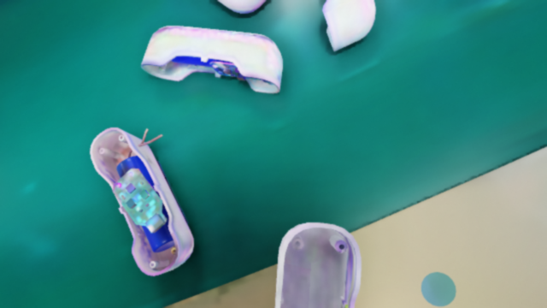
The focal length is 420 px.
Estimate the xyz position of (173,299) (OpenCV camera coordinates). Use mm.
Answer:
(-61, 88, 257)

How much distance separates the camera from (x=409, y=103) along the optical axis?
0.252m

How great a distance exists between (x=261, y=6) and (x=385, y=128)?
11.9 cm

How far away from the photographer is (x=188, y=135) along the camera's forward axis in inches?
10.95

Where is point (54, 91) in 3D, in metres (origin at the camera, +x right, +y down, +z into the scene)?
(-0.160, -0.046, 0.308)

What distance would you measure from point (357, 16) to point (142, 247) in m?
0.183

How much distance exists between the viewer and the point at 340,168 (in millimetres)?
253

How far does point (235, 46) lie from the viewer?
253mm

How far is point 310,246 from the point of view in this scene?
0.546 feet

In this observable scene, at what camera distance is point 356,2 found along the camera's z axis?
0.797 ft

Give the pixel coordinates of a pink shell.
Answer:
[116, 141]

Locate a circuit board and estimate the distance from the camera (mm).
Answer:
(137, 202), 248 mm

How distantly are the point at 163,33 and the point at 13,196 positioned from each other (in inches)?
6.23

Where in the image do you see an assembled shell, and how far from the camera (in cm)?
(192, 48), 25.9 cm

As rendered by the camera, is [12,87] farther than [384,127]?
Yes

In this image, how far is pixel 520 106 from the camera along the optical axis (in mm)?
239

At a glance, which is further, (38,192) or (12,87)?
(12,87)

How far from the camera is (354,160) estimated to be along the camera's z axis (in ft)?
0.827

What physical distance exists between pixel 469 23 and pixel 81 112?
26.3 cm

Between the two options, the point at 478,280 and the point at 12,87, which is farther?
the point at 12,87
